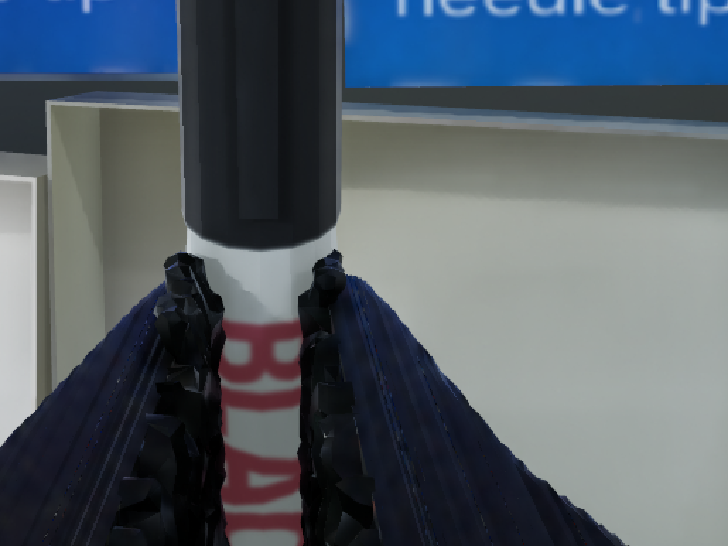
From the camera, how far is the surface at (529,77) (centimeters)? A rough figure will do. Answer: 17 centimeters
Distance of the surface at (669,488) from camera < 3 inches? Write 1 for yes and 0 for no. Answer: 0
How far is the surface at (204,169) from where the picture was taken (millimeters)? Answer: 81 millimeters
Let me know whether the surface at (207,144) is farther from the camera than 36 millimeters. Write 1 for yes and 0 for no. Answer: 1
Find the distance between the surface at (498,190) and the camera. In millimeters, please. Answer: 200 millimeters
